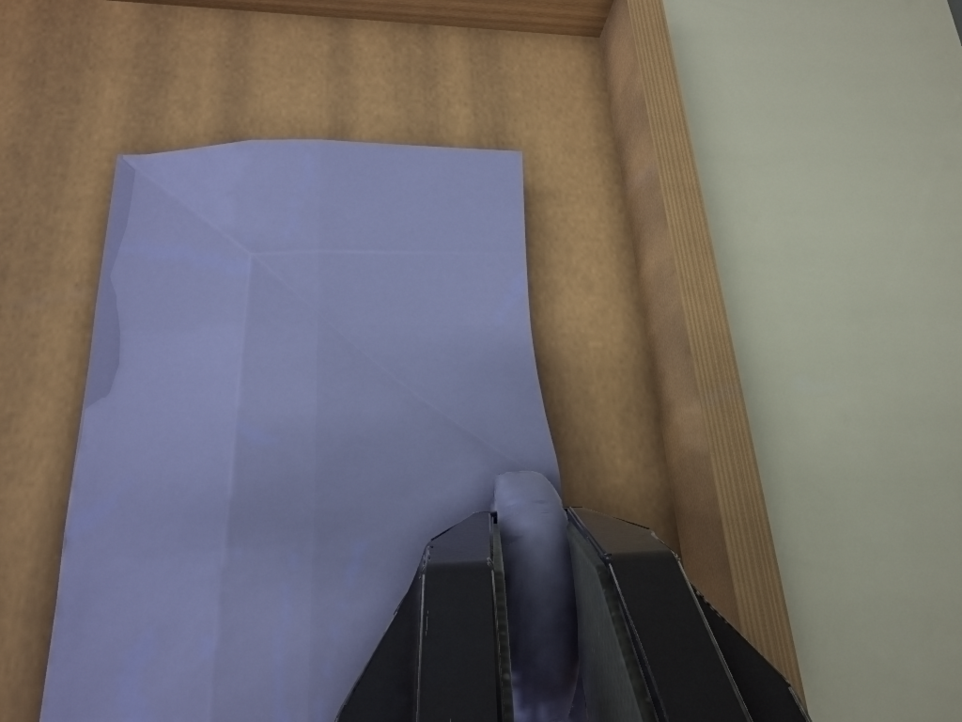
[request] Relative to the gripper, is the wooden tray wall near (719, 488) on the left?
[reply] no
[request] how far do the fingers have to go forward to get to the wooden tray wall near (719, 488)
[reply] It's 11 millimetres.
